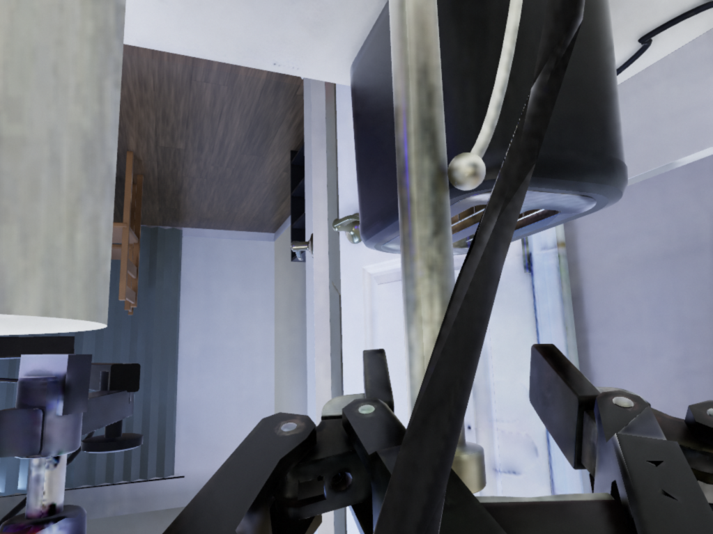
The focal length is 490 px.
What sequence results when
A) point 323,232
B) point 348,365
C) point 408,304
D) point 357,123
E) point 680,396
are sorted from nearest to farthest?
point 408,304 < point 357,123 < point 680,396 < point 348,365 < point 323,232

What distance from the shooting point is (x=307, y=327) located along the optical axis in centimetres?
180.4

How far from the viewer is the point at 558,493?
63.2cm

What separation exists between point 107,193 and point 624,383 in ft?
1.956

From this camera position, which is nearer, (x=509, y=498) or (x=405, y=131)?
(x=509, y=498)

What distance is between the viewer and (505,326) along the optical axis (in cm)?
73.2

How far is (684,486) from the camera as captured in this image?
0.082m

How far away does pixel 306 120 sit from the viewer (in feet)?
6.336

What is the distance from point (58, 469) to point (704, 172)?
1.937 feet

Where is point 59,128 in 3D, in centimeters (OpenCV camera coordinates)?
(-6.8, -3.2, 11.2)

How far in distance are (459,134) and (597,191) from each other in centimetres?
10.1

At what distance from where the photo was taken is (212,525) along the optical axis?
0.275ft

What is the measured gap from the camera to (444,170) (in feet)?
0.668

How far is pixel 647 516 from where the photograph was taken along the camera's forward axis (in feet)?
0.247

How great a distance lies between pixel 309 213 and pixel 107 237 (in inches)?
67.55

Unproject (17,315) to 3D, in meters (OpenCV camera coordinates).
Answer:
(-0.069, 0.010, 0.098)

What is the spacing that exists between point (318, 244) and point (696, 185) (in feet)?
2.470

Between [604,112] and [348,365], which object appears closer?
[604,112]

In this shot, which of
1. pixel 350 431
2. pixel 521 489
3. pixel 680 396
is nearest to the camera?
pixel 350 431

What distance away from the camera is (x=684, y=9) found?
16.84 inches

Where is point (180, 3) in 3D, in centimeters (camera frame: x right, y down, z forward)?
(-14.5, -21.8, 40.2)

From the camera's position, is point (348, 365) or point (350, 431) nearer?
point (350, 431)

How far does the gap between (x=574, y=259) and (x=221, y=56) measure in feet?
1.612
